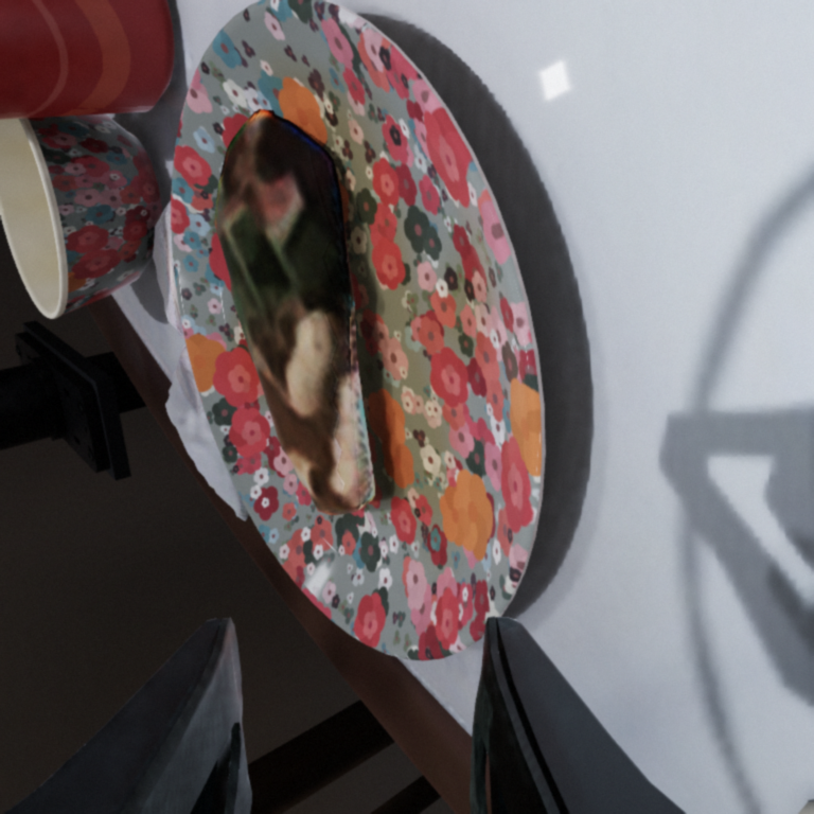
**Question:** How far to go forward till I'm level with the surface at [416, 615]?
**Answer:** About 0.125 m, forward only.

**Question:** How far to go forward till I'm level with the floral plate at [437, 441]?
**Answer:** About 0.138 m, forward only.

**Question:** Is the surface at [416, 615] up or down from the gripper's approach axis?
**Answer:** In the end effector's frame, pointing straight at the surface at [416, 615] requires the gripper to move down.

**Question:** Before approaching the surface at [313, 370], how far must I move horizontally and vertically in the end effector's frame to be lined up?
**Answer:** Aligning the claw with the surface at [313, 370] in the gripper frame takes 0.019 m left and 0.033 m down.

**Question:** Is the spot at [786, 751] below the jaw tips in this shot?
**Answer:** Yes.

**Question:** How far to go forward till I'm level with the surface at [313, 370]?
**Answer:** About 0.153 m, forward only.

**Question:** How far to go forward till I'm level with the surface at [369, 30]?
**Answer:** About 0.142 m, forward only.

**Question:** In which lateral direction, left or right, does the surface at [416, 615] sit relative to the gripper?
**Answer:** Right, no doubt.

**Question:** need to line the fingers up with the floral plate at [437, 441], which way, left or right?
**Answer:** right

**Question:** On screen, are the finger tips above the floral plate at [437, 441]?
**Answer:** No.

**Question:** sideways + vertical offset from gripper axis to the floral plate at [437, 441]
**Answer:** The gripper should go 0.020 m right and 0.051 m down.

